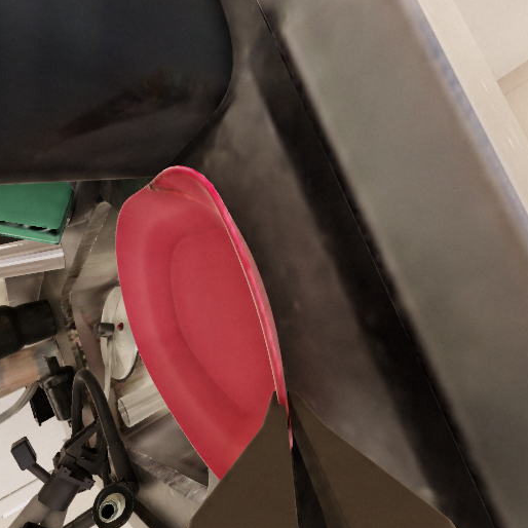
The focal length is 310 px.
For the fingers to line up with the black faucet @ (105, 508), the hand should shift 20 centimeters to the left.
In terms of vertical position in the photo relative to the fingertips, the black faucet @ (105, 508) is further down.
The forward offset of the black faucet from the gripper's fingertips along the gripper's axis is 18 centimeters.
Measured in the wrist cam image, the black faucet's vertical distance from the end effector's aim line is 31 centimeters down.
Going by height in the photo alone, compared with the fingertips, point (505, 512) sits lower.
